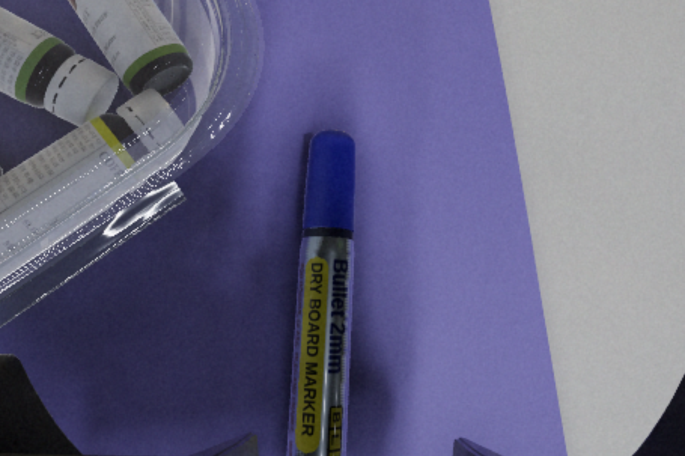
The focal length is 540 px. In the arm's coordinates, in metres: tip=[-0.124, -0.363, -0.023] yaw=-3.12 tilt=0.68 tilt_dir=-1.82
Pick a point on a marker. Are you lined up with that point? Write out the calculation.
Marker: at (330, 307)
Where the gripper would land if lowered straight down: (341, 431)
Gap right in the picture ≈ -0.005 m
Gap up in the picture ≈ 0.038 m
Picture right, in the arm's axes = (cos(yaw), sin(yaw)) = (cos(-3.12), sin(-3.12)) = (-1.000, -0.022)
Picture up, in the arm's axes = (-sin(yaw), cos(yaw)) = (0.022, -1.000)
Move = gap right * picture right + gap up * picture up = -0.005 * (-1.000, -0.022) + 0.038 * (0.022, -1.000) = (0.006, -0.038) m
Target = tip + move = (-0.124, -0.363) + (0.006, -0.038) = (-0.118, -0.401) m
Distance to move = sqrt(0.006^2 + (-0.038)^2) = 0.038 m
Lined up (within 0.02 m)? 0.038 >= 0.02, so no
